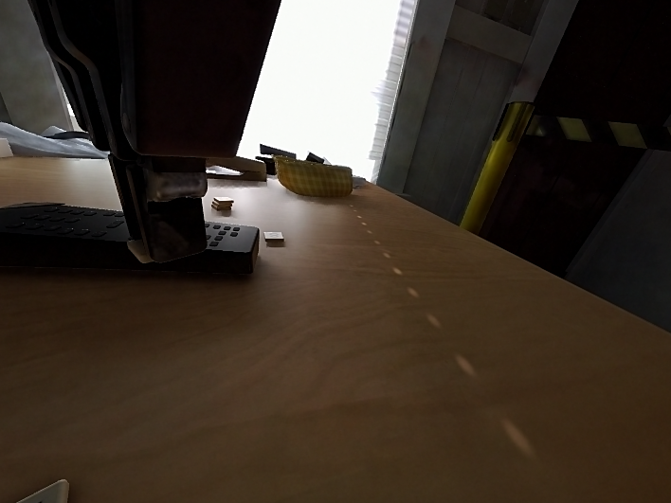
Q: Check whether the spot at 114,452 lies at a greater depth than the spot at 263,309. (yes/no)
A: no
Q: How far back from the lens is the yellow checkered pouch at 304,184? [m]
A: 0.437
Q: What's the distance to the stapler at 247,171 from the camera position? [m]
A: 0.483
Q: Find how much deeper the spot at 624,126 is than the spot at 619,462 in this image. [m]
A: 0.461
